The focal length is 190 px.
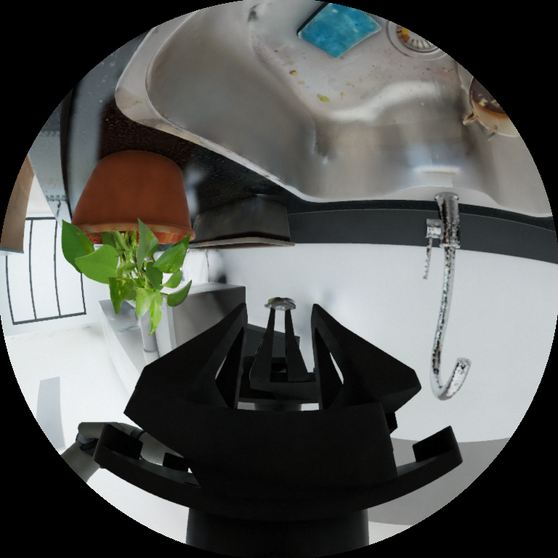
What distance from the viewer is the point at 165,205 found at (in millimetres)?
191

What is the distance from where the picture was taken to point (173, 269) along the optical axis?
23.0cm

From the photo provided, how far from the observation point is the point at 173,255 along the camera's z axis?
8.61 inches

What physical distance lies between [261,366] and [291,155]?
35.8cm

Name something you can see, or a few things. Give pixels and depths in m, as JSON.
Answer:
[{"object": "large terracotta pot", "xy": [125, 183], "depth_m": 0.150}, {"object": "dark rectangular planter", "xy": [252, 231], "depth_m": 0.396}, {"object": "faucet lever", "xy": [429, 232], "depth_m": 0.270}]

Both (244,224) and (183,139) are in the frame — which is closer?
(183,139)

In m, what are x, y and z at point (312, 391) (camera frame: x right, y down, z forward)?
(0.033, 0.110, 0.166)

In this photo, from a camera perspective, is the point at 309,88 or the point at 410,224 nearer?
the point at 309,88

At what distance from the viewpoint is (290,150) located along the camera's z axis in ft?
1.037

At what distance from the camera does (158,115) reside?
11.1 centimetres

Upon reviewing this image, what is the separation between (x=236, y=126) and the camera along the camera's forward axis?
20.1cm

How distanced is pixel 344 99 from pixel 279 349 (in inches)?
27.71

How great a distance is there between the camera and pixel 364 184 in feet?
1.165

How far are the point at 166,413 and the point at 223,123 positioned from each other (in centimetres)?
27.8

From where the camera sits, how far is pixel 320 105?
0.999 ft

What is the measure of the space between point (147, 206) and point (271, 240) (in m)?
0.277

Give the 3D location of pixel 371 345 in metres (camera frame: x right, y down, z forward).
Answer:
(0.034, 0.025, 0.063)

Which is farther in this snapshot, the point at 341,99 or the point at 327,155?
the point at 327,155
